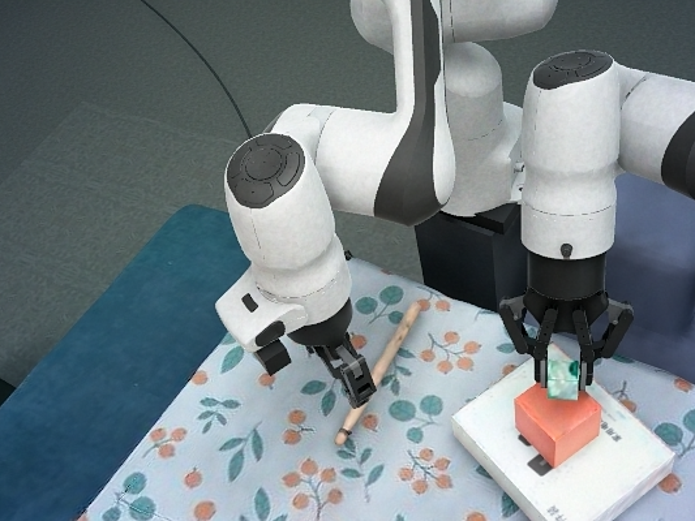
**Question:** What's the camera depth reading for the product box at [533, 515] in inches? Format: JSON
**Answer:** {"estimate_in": 38.6}

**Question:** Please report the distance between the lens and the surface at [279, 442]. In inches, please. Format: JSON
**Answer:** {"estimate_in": 44.4}

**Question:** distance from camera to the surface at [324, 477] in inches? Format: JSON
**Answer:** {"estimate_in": 42.7}

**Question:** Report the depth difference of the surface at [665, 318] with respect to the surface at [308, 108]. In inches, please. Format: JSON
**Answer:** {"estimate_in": 18.9}

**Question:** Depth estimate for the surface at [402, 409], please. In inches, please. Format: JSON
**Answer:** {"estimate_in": 44.3}

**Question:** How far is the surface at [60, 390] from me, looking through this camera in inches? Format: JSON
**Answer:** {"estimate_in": 49.0}

